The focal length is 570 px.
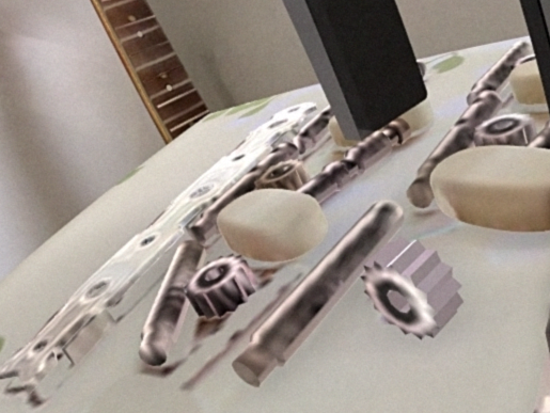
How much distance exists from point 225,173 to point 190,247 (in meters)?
0.04

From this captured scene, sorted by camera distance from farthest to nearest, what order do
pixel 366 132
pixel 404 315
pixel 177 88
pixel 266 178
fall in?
pixel 177 88 > pixel 266 178 > pixel 366 132 > pixel 404 315

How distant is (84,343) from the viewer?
91 mm

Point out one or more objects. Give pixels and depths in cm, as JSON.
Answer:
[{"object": "string post", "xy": [285, 340], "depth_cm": 6.4}, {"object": "tuner gear", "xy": [431, 288], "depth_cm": 5.4}, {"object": "cream tuner key", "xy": [496, 179], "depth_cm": 6.9}]

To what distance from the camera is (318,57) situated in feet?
0.26

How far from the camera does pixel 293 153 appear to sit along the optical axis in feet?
0.42

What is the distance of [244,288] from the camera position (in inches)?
3.32

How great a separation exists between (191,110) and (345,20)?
1.370 ft

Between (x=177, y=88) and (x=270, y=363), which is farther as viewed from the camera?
(x=177, y=88)

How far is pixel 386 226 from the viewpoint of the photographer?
7.7 centimetres

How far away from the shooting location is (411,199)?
8.4 centimetres

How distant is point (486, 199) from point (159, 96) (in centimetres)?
42.1

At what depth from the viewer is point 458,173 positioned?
0.07 meters

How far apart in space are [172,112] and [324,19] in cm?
40.6

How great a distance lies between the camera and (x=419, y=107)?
11.2cm

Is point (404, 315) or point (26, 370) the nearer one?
point (404, 315)

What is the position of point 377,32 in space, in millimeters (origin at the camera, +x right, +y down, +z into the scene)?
(14, -25, 77)

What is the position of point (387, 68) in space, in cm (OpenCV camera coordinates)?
(1.6, -2.0, 7.9)
